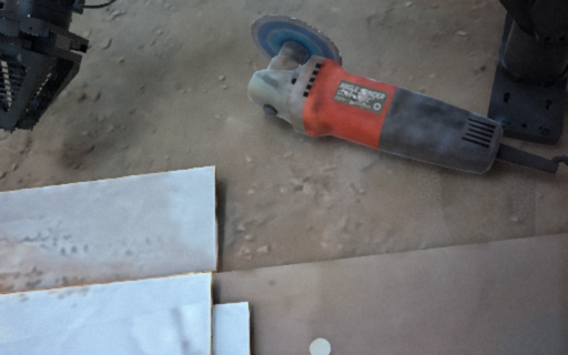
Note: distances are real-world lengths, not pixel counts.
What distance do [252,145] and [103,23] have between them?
0.984 ft

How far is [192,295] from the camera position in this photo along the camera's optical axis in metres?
0.450

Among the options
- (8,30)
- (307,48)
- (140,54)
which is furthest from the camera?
(140,54)

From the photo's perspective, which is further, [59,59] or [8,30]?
[59,59]

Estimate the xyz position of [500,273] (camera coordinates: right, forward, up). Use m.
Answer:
(0.178, 0.456, -0.079)

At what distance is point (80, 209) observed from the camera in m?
0.519

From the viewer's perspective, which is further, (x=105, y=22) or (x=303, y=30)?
(x=105, y=22)

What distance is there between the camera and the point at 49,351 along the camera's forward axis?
1.415 feet

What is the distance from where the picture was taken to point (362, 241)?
0.496m

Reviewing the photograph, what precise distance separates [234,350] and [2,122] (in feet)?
0.957

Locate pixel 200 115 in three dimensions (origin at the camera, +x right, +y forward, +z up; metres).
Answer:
(-0.091, 0.607, 0.067)

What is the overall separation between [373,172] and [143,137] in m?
0.246

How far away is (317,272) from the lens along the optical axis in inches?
18.54

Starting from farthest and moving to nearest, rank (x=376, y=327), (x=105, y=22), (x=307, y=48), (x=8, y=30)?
(x=105, y=22)
(x=307, y=48)
(x=8, y=30)
(x=376, y=327)

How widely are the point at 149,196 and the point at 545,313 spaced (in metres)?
0.352

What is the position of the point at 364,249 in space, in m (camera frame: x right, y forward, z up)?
(0.071, 0.491, -0.063)

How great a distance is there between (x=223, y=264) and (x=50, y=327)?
148 mm

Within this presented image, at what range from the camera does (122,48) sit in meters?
0.689

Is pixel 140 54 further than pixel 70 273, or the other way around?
pixel 140 54

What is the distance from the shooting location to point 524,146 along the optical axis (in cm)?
54.6

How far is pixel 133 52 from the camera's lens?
2.240 ft

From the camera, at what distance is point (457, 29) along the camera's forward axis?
2.170ft

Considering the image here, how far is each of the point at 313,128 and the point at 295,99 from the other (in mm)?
37
